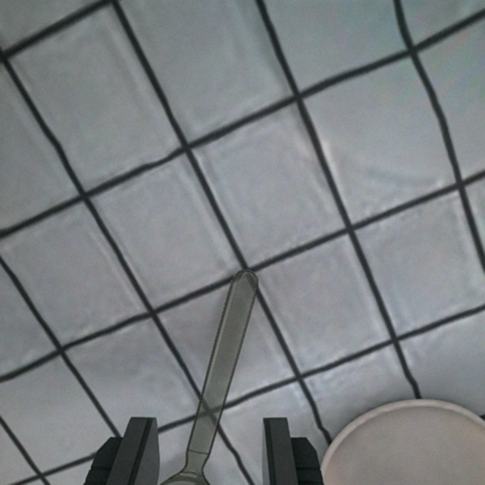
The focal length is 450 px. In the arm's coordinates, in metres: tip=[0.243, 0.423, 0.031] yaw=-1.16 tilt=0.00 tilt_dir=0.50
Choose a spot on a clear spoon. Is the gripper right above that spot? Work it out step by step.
Clear spoon: pixel (211, 416)
Spot straight below the gripper: (216, 376)
Offset right in the image ≈ -0.003 m
Offset up in the image ≈ -0.016 m
Image right, in the arm's axes = (cos(yaw), sin(yaw)) = (cos(-1.16), sin(-1.16)) = (0.399, -0.917)
Image up, in the arm's axes = (-sin(yaw), cos(yaw)) = (0.917, 0.399)
Move = offset right * image right + offset up * image up = -0.003 * (0.399, -0.917) + (-0.016) * (0.917, 0.399) = (-0.016, -0.004) m
New position = tip + move = (0.243, 0.423) + (-0.016, -0.004) = (0.227, 0.419) m
Distance to move = sqrt((-0.016)^2 + (-0.004)^2) = 0.016 m
Lined up (within 0.02 m)? 0.016 < 0.02, so yes
